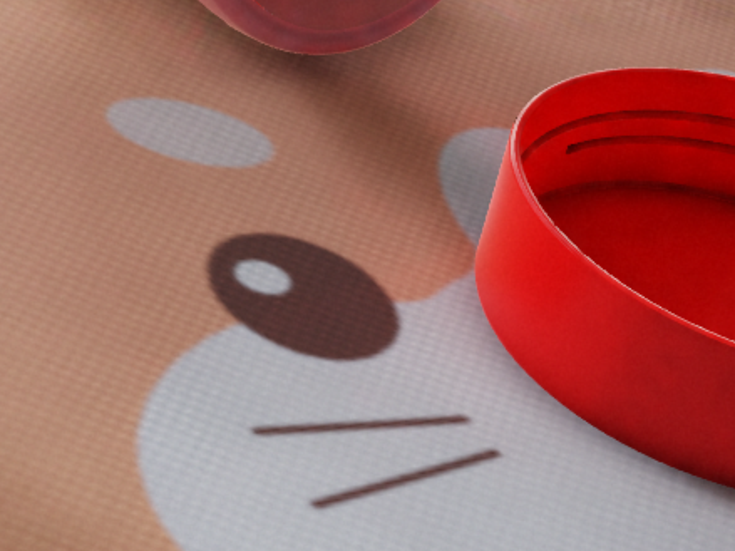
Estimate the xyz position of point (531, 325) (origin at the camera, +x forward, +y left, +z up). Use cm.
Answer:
(31.2, -1.8, -0.5)

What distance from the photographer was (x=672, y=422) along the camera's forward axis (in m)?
0.303

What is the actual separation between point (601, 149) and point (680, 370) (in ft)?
0.181

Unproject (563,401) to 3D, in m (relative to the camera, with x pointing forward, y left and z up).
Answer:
(0.310, -0.021, -0.014)

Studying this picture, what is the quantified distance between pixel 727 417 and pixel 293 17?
8.3cm

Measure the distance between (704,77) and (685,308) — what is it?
0.033 meters

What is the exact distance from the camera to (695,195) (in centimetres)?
35.7

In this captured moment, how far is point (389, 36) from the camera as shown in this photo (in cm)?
36.4

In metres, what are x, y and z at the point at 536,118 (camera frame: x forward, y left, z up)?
(0.332, -0.019, 0.018)

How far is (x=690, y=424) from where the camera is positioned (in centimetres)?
30.3

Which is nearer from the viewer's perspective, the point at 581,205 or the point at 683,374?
the point at 683,374

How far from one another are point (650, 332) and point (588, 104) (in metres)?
0.050

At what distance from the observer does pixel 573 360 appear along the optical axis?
0.308 m

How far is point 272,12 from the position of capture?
34.9 cm

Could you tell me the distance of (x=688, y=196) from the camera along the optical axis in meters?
0.356

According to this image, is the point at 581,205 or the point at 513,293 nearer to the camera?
the point at 513,293

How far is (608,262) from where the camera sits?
33.7 centimetres

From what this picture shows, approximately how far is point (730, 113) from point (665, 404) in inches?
2.41

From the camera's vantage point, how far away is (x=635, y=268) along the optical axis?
33.8 centimetres

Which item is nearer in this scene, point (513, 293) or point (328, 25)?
point (513, 293)
